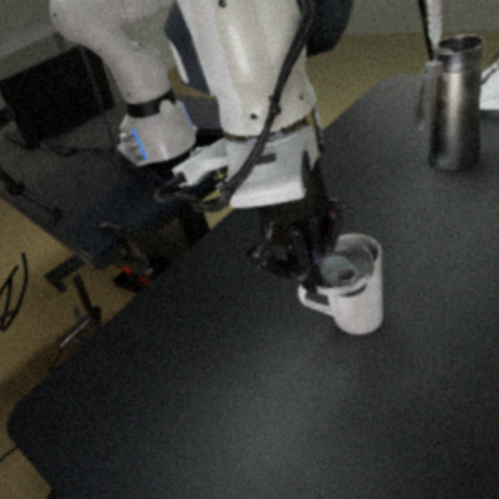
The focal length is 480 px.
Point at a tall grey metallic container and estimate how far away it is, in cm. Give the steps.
Location: (451, 81)
Edge pixels: (445, 171), (451, 37)
Size in the image = √((451 - 445)² + (171 - 37)²) = 134 px
True size ≈ 24.2 cm
Depth = focal length × true size / size in the image = 480 × 24.2 / 134 = 86.7 cm
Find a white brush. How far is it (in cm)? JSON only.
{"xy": [435, 15], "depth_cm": 79.8}
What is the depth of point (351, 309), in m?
0.661
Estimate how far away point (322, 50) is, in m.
0.474
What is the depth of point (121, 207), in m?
1.060
